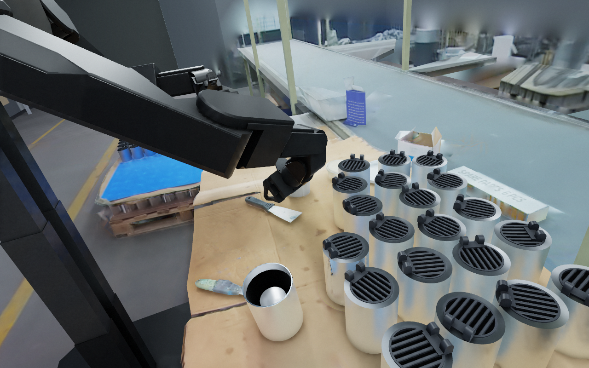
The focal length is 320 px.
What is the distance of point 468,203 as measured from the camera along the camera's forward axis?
2.147 ft

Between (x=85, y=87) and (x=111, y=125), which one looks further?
(x=111, y=125)

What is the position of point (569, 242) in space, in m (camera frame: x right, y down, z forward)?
(0.654, 0.139, 0.767)

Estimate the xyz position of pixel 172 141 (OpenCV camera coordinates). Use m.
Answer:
(-0.167, -0.058, 0.440)

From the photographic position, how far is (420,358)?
39.3cm

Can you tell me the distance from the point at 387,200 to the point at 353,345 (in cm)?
33.9

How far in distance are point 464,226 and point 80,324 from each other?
0.889 metres

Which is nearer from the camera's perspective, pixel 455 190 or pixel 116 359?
pixel 455 190

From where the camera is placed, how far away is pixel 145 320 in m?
1.274

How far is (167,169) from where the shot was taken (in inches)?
97.45

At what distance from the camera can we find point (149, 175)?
7.929 ft

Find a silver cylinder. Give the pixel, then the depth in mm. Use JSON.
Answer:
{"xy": [369, 291], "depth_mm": 494}

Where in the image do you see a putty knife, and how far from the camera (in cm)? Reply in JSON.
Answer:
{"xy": [288, 214], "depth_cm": 86.9}

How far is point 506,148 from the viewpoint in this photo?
1.204 m

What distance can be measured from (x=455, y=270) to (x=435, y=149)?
2.189 feet

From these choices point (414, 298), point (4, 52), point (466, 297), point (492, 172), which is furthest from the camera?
point (492, 172)

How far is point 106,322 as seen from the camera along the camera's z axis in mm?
827

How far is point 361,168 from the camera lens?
0.833m

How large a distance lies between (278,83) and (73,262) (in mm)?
2181
